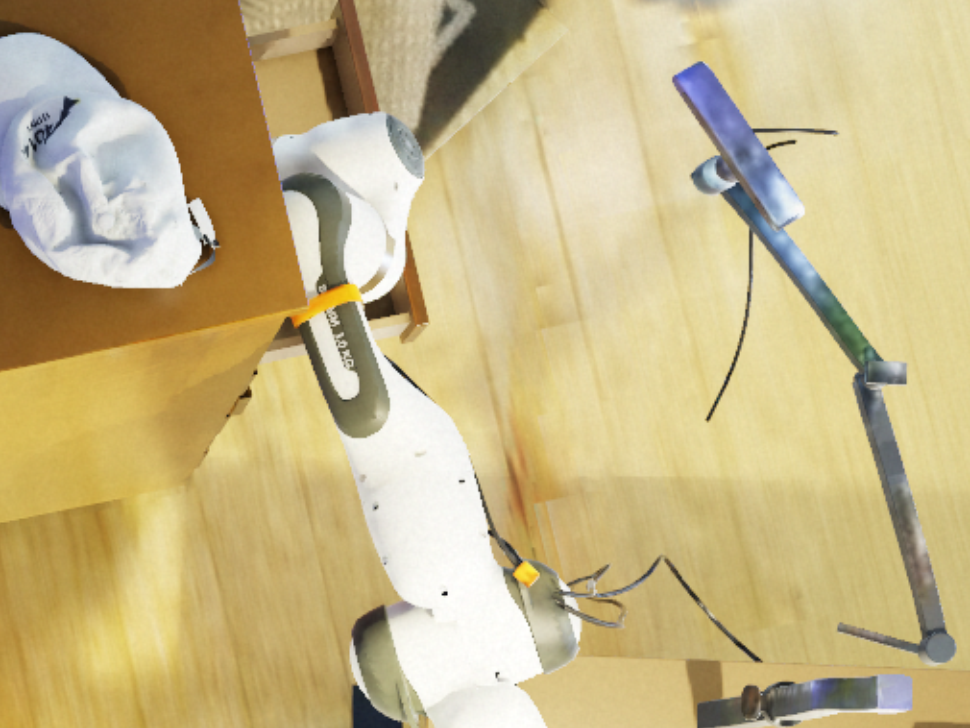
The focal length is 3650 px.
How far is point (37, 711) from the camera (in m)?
4.740
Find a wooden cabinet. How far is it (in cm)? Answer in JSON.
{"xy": [68, 417], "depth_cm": 378.0}
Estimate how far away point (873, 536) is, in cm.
480.3
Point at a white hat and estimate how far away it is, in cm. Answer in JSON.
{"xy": [68, 133], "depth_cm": 328.6}
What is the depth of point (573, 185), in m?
4.877
